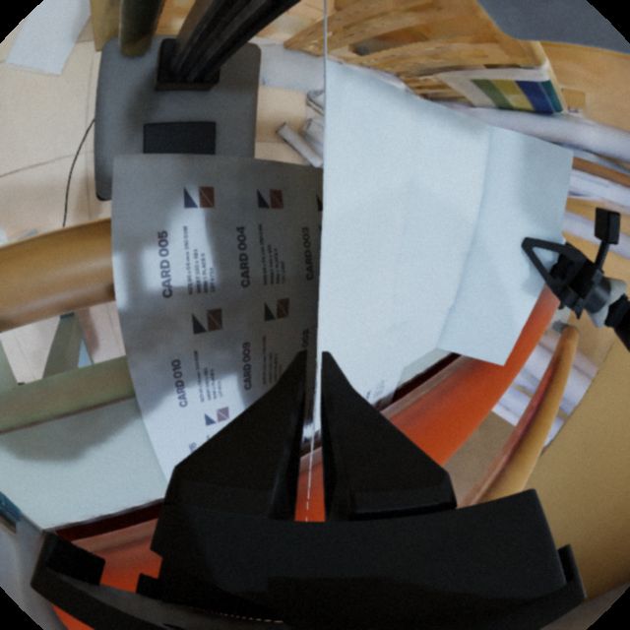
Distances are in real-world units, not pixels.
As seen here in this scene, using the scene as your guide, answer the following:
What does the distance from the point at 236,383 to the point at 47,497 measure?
0.760 ft

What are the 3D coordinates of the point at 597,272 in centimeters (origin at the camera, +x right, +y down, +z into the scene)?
(32.6, -5.0, 21.4)

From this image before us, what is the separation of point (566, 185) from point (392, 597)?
0.41m

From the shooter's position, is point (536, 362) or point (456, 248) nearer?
point (456, 248)

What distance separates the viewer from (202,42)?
29.3cm

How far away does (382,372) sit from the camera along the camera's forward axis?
1.156ft

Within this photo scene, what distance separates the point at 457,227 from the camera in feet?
0.97

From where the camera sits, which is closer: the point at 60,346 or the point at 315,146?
the point at 60,346

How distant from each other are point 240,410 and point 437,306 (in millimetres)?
271

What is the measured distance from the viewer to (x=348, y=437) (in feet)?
0.18

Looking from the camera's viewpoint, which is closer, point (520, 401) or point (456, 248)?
point (456, 248)

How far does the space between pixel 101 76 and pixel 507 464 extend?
1.23 metres

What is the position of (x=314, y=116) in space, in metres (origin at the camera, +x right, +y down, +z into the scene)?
(-0.002, -0.812, 0.980)

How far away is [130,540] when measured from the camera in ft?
0.54

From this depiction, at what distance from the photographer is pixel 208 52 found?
0.34 meters

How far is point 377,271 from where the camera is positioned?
0.848 feet

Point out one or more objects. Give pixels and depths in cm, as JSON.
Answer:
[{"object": "brown tube", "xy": [531, 437], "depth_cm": 42.5}, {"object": "white sheet", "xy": [421, 183], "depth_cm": 24.4}]

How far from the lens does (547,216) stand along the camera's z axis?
0.26 meters
